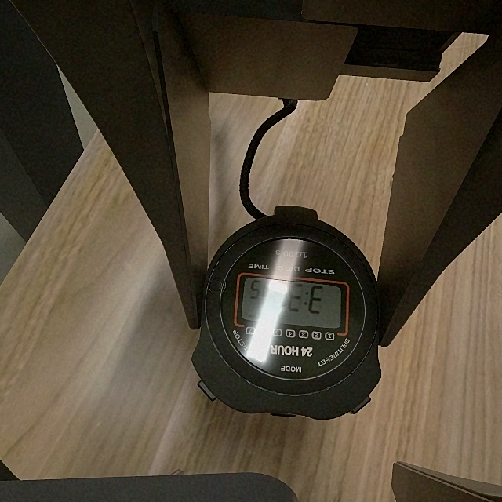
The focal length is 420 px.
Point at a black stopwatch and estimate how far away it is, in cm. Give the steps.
Pixel: (296, 309)
Opposite edges: (281, 416), (300, 206)
Span in the image = sqrt((300 - 281)^2 + (416 - 206)^2) = 211 px
Actual span: about 7.0 cm
Distance from the camera = focal length * actual span / span in the image = 420 * 7.0 / 211 = 13.9 cm
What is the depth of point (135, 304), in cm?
23.0
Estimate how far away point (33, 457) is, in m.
0.196
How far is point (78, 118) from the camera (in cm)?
123.1
